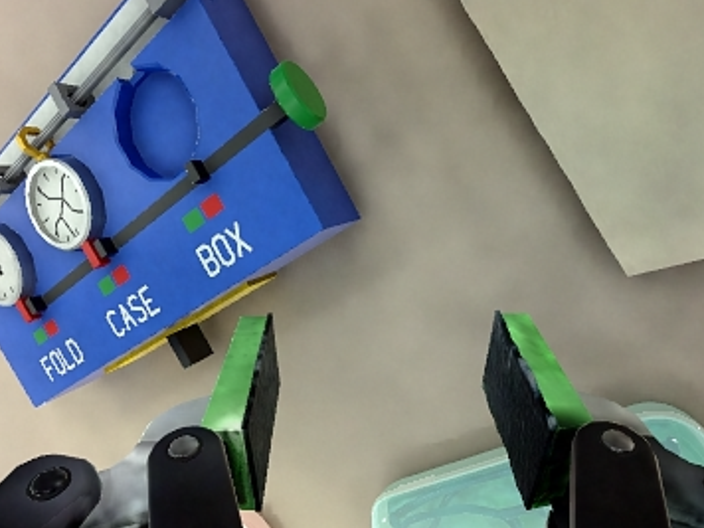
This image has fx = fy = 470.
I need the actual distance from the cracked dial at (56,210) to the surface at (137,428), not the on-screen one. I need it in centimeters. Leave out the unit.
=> 16.9
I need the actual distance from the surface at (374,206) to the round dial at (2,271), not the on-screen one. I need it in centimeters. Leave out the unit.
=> 22.0
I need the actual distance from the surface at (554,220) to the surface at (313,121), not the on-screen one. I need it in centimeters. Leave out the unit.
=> 10.8
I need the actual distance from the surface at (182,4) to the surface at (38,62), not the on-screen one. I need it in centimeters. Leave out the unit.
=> 15.6
